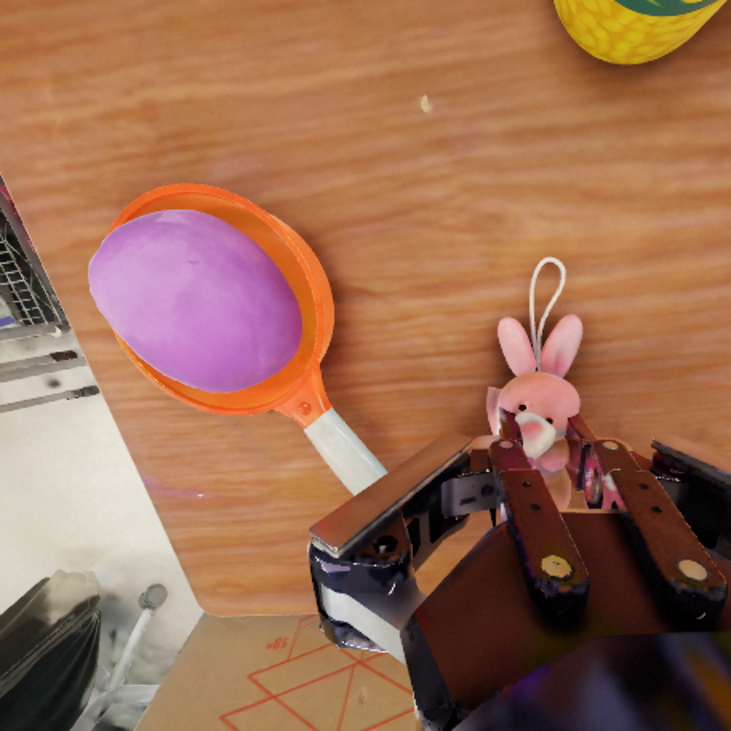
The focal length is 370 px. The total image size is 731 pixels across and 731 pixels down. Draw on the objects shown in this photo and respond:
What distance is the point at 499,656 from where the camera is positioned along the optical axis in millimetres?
52

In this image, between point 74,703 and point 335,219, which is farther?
point 74,703

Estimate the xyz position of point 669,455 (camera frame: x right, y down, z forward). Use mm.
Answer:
(96, 29, 90)

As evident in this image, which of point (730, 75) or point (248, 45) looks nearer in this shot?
point (730, 75)

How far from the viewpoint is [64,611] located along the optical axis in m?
1.27

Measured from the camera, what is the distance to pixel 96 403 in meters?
1.30

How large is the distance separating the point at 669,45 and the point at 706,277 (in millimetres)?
84

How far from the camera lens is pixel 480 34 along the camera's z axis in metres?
0.14

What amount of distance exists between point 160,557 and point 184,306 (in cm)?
158.1

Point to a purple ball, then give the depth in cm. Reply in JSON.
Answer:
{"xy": [146, 267], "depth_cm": 13.6}

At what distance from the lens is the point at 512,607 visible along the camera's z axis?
0.195 feet

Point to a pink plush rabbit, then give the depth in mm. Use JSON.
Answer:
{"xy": [539, 400], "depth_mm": 134}

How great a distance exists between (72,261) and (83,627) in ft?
4.71

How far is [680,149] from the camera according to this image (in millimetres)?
122

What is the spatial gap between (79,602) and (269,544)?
1.44 metres

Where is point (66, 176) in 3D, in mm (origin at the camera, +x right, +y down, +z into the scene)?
(-117, -77, 206)

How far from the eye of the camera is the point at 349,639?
3.25 inches

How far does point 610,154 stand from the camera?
0.13m

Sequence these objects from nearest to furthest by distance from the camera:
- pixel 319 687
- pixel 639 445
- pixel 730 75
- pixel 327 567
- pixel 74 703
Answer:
pixel 327 567, pixel 730 75, pixel 639 445, pixel 319 687, pixel 74 703
